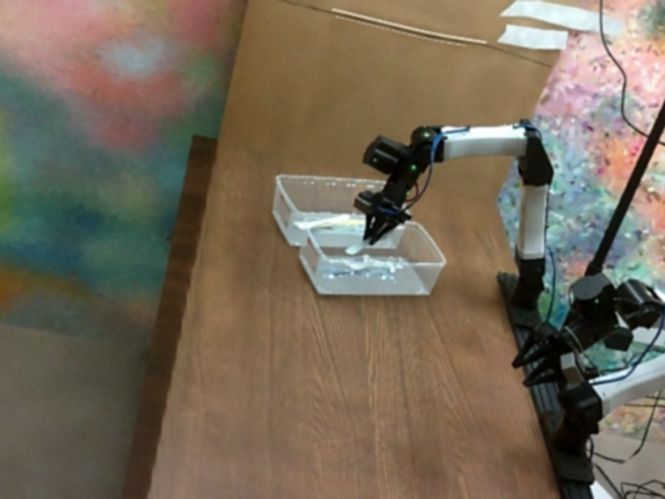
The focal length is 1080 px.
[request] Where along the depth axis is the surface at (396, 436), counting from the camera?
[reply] 2.09 m.
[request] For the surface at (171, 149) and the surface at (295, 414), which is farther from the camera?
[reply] The surface at (171, 149).
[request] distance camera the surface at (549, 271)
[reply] 3.21 m.
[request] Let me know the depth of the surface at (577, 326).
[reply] 1.95 m.
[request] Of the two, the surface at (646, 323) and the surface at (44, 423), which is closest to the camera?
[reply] The surface at (646, 323).
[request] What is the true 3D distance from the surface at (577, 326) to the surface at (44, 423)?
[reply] 1.63 m.
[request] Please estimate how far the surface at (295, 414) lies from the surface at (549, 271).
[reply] 1.37 m.
